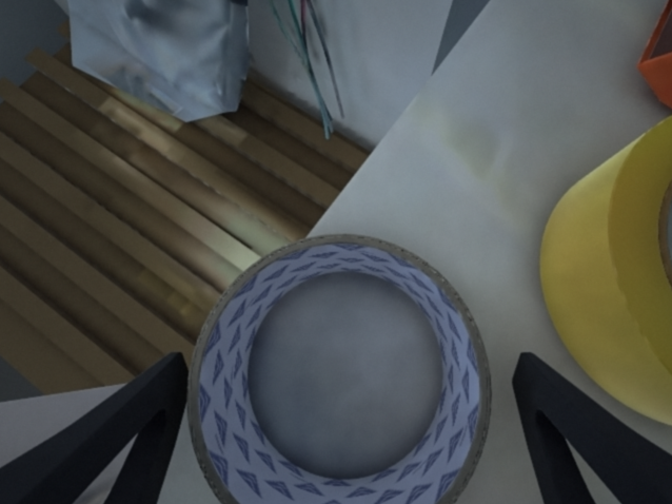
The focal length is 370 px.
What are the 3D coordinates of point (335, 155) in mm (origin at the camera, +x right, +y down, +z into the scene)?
(1, -175, 660)

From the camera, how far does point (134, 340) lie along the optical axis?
63.3 cm

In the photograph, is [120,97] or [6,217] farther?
[120,97]

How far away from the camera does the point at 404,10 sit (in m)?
0.378

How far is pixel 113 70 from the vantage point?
2.366ft

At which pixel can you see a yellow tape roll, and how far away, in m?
[616, 244], 0.106 m

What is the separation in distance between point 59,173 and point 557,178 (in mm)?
832

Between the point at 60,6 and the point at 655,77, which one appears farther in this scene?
the point at 60,6

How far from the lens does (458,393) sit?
11.9cm

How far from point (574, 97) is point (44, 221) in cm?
82.2

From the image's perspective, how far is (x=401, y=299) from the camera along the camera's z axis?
0.494 feet

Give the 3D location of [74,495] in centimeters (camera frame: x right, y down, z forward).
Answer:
(-4.8, 4.5, 7.4)

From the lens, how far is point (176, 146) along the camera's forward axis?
68.4cm

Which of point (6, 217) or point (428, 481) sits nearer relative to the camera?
point (428, 481)

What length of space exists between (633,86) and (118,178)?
0.735 metres

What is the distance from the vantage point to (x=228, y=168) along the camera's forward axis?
0.695 m

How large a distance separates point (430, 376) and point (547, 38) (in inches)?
6.88

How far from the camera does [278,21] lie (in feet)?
1.438
